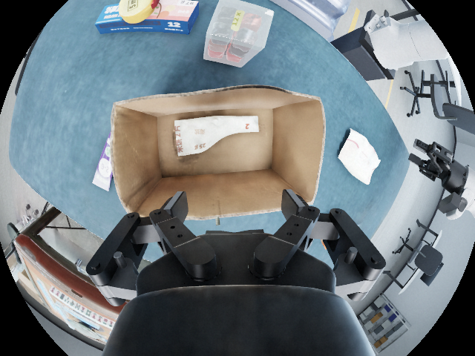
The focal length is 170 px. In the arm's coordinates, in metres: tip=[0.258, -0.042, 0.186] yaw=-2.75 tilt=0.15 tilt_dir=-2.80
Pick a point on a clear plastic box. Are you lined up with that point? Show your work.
Clear plastic box: at (243, 54)
Going straight down, the gripper lands at: (220, 159)
Error right in the image ≈ 0.033 m
Error up in the image ≈ 0.178 m
Image right, in the arm's axes = (cos(yaw), sin(yaw)) = (cos(-2.75), sin(-2.75)) = (-0.924, -0.382)
Image up, in the arm's axes = (-sin(yaw), cos(yaw)) = (0.382, -0.924)
Move = error right · image right + error up · image up = 0.033 · (-0.924, -0.382) + 0.178 · (0.382, -0.924) = (0.038, -0.177) m
New position = tip + move = (0.258, -0.042) + (0.038, -0.177) = (0.296, -0.219) m
Distance to move = √(0.038² + (-0.177)²) = 0.181 m
Lined up (within 0.02 m)? 0.181 ≥ 0.02, so no
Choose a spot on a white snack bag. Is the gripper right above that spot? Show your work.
White snack bag: at (197, 142)
Going straight down, the gripper lands at: (220, 159)
Error right in the image ≈ -0.039 m
Error up in the image ≈ 0.037 m
Image right, in the arm's axes = (cos(yaw), sin(yaw)) = (cos(-2.75), sin(-2.75)) = (-0.924, -0.382)
Image up, in the arm's axes = (-sin(yaw), cos(yaw)) = (0.382, -0.924)
Move = error right · image right + error up · image up = -0.039 · (-0.924, -0.382) + 0.037 · (0.382, -0.924) = (0.050, -0.019) m
New position = tip + move = (0.258, -0.042) + (0.050, -0.019) = (0.308, -0.061) m
Distance to move = √(0.050² + (-0.019)²) = 0.053 m
Lined up (within 0.02 m)? 0.053 ≥ 0.02, so no
